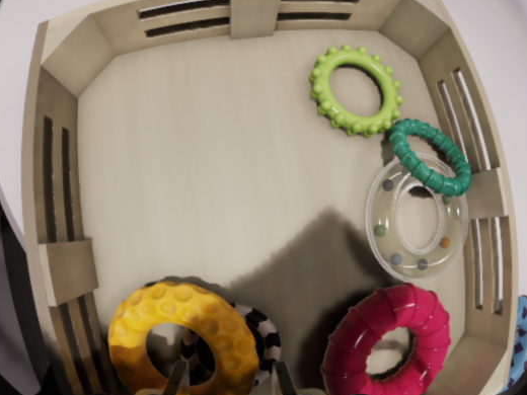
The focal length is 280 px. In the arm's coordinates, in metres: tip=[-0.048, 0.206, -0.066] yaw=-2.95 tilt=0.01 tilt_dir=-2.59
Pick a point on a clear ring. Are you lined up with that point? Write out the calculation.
Clear ring: pixel (451, 235)
Going straight down, the gripper lands at: (231, 366)
Gap right in the image ≈ 0.142 m
Gap up in the image ≈ 0.072 m
Image right, in the arm's axes = (cos(yaw), sin(yaw)) = (cos(-2.95), sin(-2.95)) = (-0.982, -0.190)
Image up, in the arm's axes = (-sin(yaw), cos(yaw)) = (0.190, -0.982)
Move = gap right * image right + gap up * image up = 0.142 * (-0.982, -0.190) + 0.072 * (0.190, -0.982) = (-0.126, -0.098) m
New position = tip + move = (-0.048, 0.206) + (-0.126, -0.098) = (-0.174, 0.108) m
Length of the move = sqrt((-0.126)^2 + (-0.098)^2) = 0.160 m
Lined up (within 0.02 m)? 0.160 >= 0.02, so no
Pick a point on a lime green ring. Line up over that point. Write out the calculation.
Lime green ring: pixel (367, 128)
Going straight down, the gripper lands at: (231, 366)
Gap right in the image ≈ 0.084 m
Gap up in the image ≈ 0.142 m
Image right, in the arm's axes = (cos(yaw), sin(yaw)) = (cos(-2.95), sin(-2.95)) = (-0.982, -0.190)
Image up, in the arm's axes = (-sin(yaw), cos(yaw)) = (0.190, -0.982)
Move = gap right * image right + gap up * image up = 0.084 * (-0.982, -0.190) + 0.142 * (0.190, -0.982) = (-0.056, -0.155) m
New position = tip + move = (-0.048, 0.206) + (-0.056, -0.155) = (-0.104, 0.051) m
Length of the move = sqrt((-0.056)^2 + (-0.155)^2) = 0.165 m
Lined up before moving (within 0.02 m)? 0.165 >= 0.02, so no
